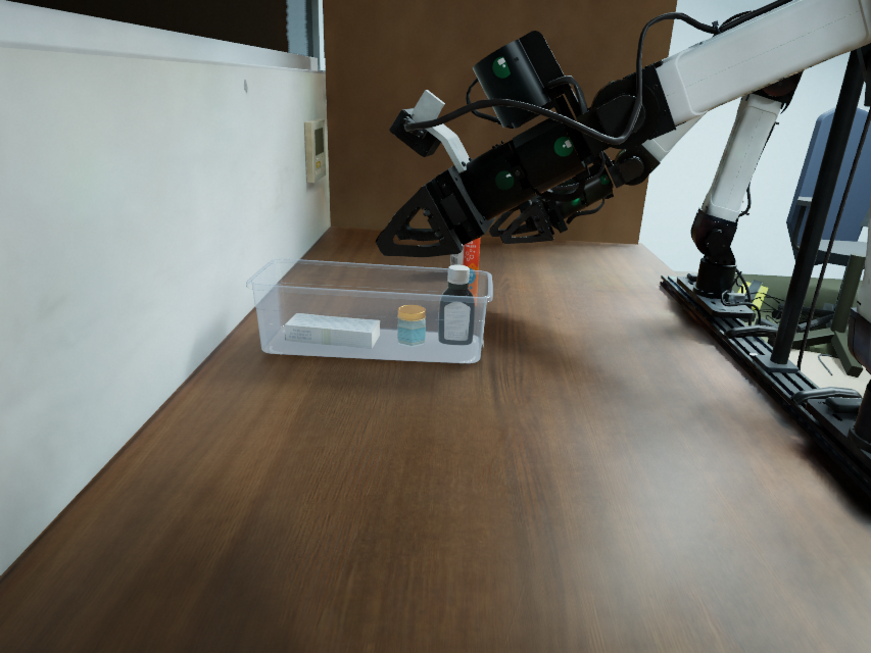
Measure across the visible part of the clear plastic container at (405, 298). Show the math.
Actual span ≈ 29.5 cm
Edges: (255, 305), (484, 316)
Span in the image = √((484 - 255)² + (316 - 305)²) = 229 px
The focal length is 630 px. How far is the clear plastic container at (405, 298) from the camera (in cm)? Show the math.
Distance from the camera = focal length · actual span / span in the image = 630 · 29.5 / 229 = 81.2 cm
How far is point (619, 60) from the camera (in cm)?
148.4
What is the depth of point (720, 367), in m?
0.929
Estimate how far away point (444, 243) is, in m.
0.581
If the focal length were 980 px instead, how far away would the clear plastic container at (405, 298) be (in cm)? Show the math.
Distance from the camera = focal length · actual span / span in the image = 980 · 29.5 / 229 = 126.2 cm
